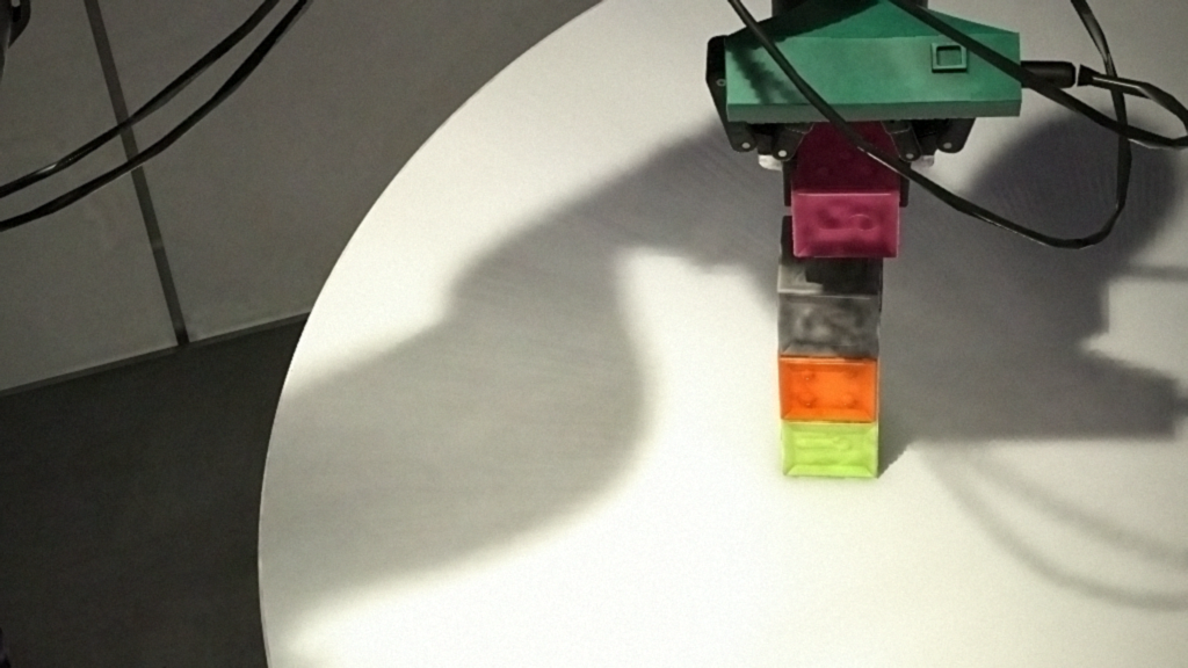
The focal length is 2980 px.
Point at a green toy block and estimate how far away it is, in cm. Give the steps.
Location: (855, 445)
Endpoints: (781, 434), (878, 434)
Apparent size = 878 - 781 = 97 px
True size ≈ 5.4 cm
Depth = focal length · true size / apparent size = 2980 · 5.4 / 97 = 165.9 cm
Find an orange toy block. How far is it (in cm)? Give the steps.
Location: (810, 396)
Endpoints: (778, 383), (878, 387)
Apparent size = √((878 - 778)² + (387 - 383)²) = 100 px
True size ≈ 5.4 cm
Depth = focal length · true size / apparent size = 2980 · 5.4 / 100 = 160.9 cm
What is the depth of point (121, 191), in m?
2.571
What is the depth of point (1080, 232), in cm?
178.8
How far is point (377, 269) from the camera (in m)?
1.805
